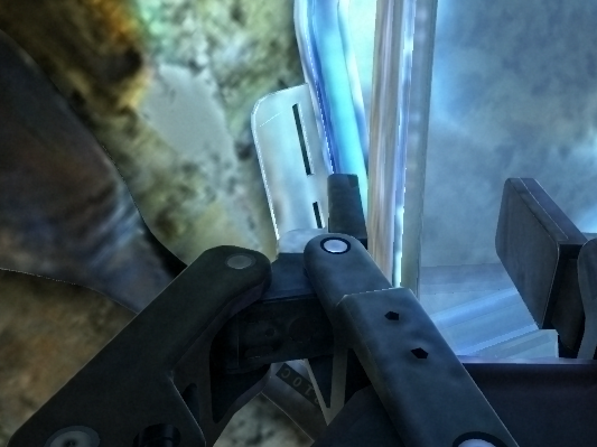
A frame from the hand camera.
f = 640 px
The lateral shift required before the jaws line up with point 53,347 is 0.119 m to the left.
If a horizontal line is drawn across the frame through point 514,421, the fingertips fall above it.
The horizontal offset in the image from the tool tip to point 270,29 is 0.044 m to the left.
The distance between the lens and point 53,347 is 0.223 m.
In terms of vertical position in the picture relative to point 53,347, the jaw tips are further up.
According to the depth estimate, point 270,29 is 0.219 m from the camera.
